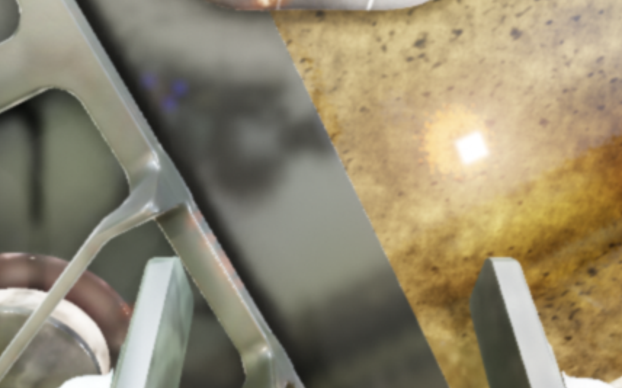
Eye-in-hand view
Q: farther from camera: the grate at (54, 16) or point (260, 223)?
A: Point (260, 223)
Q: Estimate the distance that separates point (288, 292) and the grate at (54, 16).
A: 16.2 centimetres
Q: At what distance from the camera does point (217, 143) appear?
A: 23.6 centimetres
